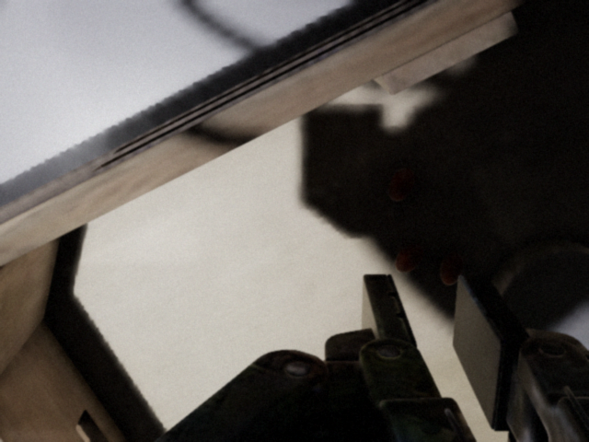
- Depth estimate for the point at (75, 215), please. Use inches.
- The camera is separated from the point at (75, 215) by 5.9in.
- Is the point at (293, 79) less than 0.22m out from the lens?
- Yes.
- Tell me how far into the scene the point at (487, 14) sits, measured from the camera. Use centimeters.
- The z-distance from the camera to the point at (487, 14) is 13.8cm.
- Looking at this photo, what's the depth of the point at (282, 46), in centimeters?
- From the viewpoint of this photo, the point at (282, 46) is 19.0cm away.
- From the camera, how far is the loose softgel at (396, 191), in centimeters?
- The loose softgel at (396, 191) appears at a camera distance of 19.5cm.
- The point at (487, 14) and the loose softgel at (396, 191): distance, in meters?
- The actual distance between the point at (487, 14) and the loose softgel at (396, 191) is close to 0.067m.
